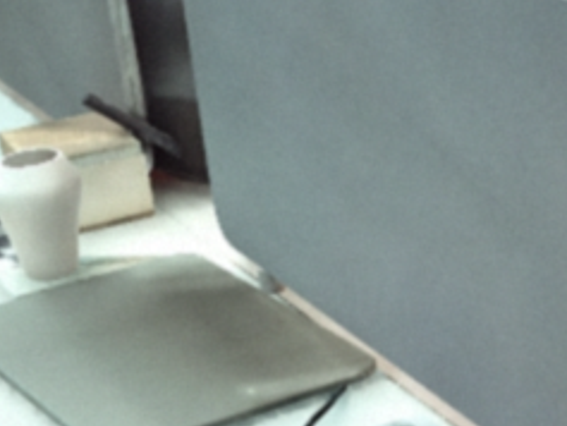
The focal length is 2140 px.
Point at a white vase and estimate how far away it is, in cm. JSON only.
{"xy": [41, 233], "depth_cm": 178.5}
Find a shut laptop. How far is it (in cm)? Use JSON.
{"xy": [209, 353], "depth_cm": 163.1}
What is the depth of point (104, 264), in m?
1.839
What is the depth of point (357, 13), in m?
1.437
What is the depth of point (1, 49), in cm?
235.4
